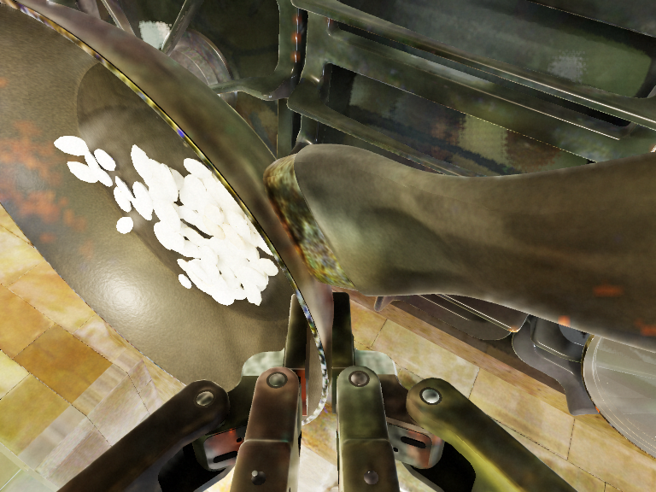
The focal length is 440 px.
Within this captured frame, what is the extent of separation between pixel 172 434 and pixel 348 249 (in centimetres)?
6.2

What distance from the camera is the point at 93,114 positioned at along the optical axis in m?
0.198

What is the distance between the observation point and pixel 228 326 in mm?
251

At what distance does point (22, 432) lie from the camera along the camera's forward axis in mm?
375

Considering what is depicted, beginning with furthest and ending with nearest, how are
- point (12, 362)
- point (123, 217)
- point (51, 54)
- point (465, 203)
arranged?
point (12, 362) > point (123, 217) > point (51, 54) > point (465, 203)

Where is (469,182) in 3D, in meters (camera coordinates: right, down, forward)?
(0.022, -0.010, 0.067)

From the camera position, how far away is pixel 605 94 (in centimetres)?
20.0

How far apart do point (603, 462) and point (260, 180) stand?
0.446 metres

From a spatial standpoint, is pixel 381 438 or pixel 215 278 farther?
pixel 215 278

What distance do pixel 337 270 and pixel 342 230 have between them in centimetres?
1.6

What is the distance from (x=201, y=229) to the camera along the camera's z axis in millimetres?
203

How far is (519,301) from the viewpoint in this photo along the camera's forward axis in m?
0.066

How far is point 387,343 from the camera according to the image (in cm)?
46.1

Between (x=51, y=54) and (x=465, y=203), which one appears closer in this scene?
(x=465, y=203)

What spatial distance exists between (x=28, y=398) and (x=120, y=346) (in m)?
0.083

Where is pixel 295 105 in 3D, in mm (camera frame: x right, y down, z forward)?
(-21, -91, 286)

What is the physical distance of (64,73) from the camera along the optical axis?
0.602 feet
